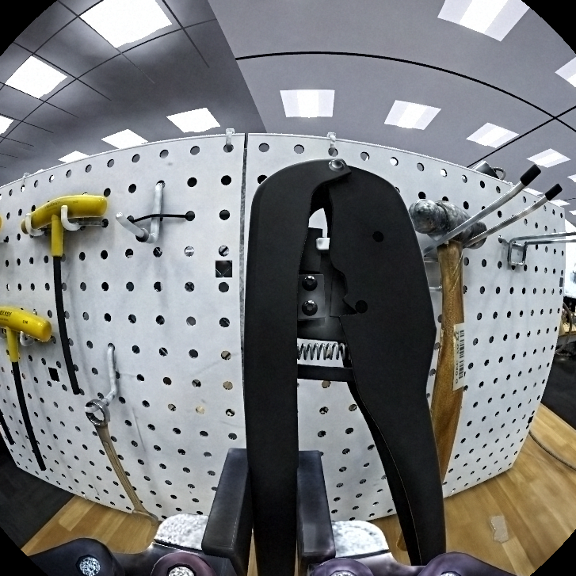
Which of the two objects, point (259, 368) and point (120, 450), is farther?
point (120, 450)

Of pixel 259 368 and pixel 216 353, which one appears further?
pixel 216 353

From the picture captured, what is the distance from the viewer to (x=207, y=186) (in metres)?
0.166

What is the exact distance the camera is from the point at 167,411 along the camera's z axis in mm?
183

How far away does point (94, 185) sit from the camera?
158mm

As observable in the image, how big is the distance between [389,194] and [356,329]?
0.157 ft

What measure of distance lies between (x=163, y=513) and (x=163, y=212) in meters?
0.329

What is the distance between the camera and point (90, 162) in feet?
0.508

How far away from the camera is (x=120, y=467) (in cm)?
14.6

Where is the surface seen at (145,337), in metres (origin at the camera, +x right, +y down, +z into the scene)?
(-0.111, 0.038, 0.176)

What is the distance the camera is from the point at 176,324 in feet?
0.579

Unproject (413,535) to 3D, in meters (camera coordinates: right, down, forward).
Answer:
(0.052, 0.101, 0.061)

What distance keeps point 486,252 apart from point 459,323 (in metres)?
0.103

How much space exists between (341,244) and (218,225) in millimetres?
119

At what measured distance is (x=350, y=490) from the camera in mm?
207

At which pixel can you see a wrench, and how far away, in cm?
(104, 410), 14.1 cm

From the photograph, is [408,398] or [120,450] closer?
[408,398]

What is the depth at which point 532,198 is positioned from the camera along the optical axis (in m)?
0.186
